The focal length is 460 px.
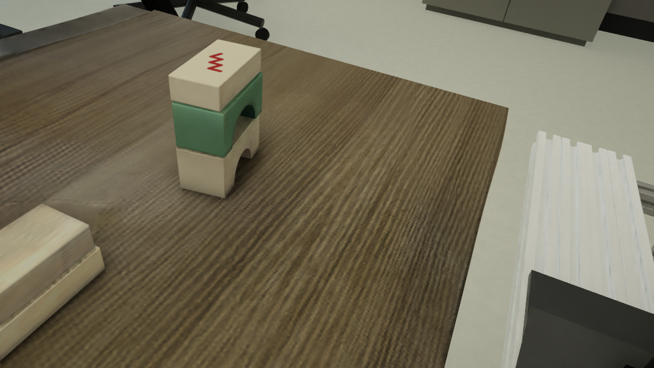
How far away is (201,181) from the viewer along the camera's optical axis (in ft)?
0.90

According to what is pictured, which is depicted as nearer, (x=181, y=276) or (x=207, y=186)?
(x=181, y=276)

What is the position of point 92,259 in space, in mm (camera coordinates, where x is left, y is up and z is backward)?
(111, -35, -216)

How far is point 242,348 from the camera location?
0.20 metres

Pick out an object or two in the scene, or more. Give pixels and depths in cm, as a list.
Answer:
- rectangular block (53, 251): 19.5 cm
- wooden rectangle (80, 276): 21.2 cm
- arch block (209, 181): 27.4 cm

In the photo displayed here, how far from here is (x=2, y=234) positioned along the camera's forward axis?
19.9 centimetres

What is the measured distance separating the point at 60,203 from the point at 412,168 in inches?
8.88

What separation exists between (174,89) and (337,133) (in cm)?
14.6

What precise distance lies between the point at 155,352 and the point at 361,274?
0.349ft

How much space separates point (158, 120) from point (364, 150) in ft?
0.51

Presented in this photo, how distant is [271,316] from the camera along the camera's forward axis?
8.53 inches

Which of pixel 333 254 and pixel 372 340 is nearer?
pixel 372 340

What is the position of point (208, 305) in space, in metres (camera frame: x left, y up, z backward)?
(0.056, -0.058, -0.218)

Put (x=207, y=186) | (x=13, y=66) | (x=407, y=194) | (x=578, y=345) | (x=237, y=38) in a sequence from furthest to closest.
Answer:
(x=237, y=38), (x=13, y=66), (x=407, y=194), (x=207, y=186), (x=578, y=345)

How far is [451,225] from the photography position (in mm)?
284

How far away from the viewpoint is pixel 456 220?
0.29 m

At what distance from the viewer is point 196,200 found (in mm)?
277

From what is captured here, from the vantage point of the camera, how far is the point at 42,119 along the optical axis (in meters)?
0.33
